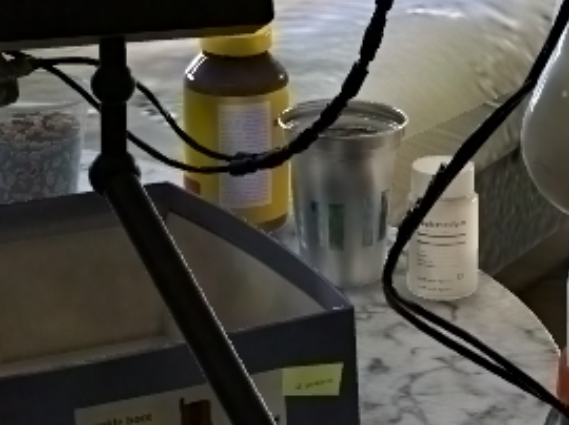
camera to the spot at (28, 413) distance pls
Give it in meters. Tell me briefly. 3.23 m from the camera.
camera to the spot at (374, 261) distance pls
Give it in meters. Tell me briefly. 3.72 m from the camera.
camera to the spot at (317, 188) distance pls
Give it in meters. Tell me briefly. 3.69 m from the camera.
camera to the spot at (47, 308) distance pls
Give it in meters. Tell me briefly. 3.57 m from the camera.
